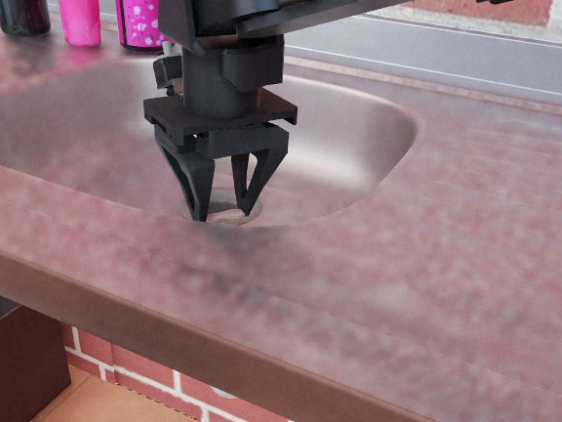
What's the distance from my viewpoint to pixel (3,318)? 1098 mm.
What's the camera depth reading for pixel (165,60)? 490 mm.
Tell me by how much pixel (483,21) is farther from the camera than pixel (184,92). 221 mm.
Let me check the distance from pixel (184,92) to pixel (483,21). 394 mm.
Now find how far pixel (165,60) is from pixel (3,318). 807 mm.
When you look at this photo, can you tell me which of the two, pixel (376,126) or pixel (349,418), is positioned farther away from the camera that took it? Pixel (376,126).
